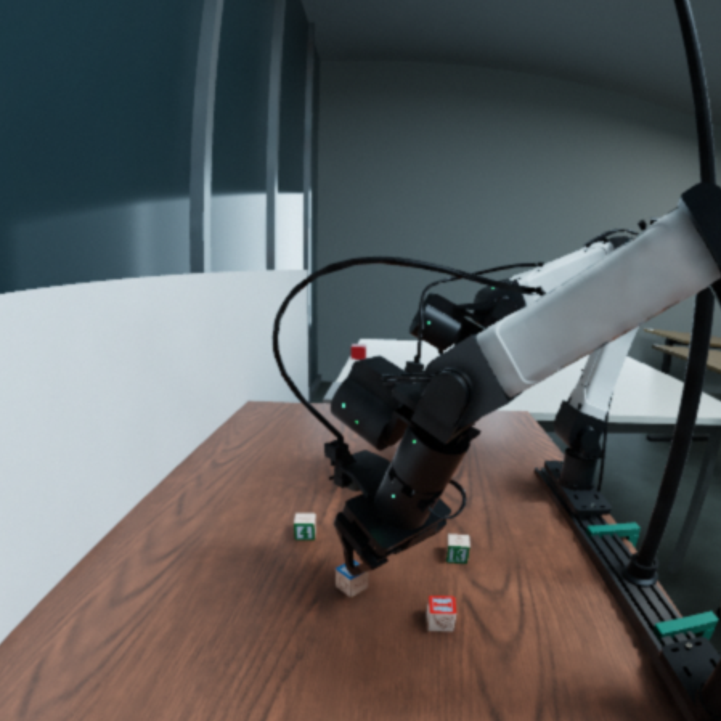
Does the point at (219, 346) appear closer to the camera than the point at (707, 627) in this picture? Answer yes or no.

No

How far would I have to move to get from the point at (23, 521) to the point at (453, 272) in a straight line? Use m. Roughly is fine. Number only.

0.56

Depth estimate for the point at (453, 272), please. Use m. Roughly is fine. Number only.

0.35

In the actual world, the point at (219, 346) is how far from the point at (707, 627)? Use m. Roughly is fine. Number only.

1.11

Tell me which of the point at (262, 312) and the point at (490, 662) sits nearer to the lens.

point at (490, 662)

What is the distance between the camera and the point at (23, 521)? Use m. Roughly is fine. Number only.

0.41

